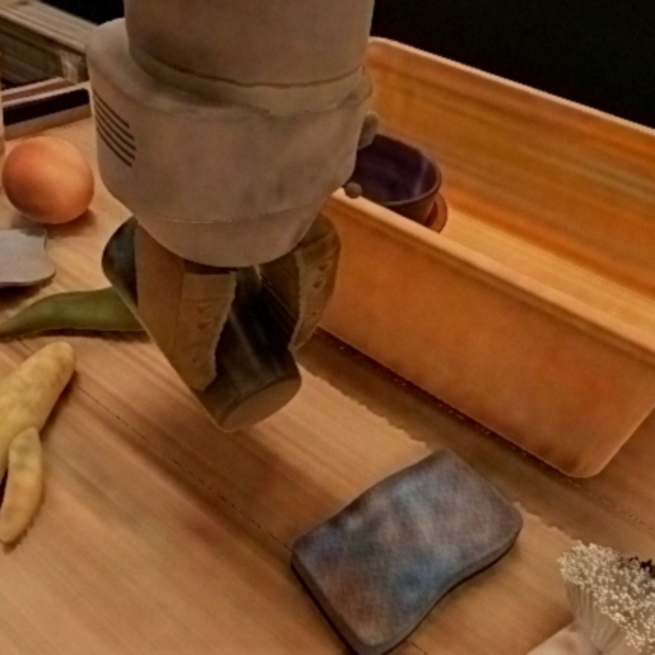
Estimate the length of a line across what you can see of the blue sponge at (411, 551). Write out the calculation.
Real size ≈ 6.7 cm
Endpoints: (365, 490), (445, 596)
Size in pixels = √((445 − 365)² + (596 − 490)²) = 133 px
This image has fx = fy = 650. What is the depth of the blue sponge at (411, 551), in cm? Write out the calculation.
Depth = focal length × real size ÷ size in pixels = 650 × 6.7 ÷ 133 = 32.7 cm
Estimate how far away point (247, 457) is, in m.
0.388
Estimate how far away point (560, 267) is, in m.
0.595
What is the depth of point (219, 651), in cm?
29.9
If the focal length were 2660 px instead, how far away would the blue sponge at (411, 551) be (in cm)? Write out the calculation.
Depth = focal length × real size ÷ size in pixels = 2660 × 6.7 ÷ 133 = 134.0 cm
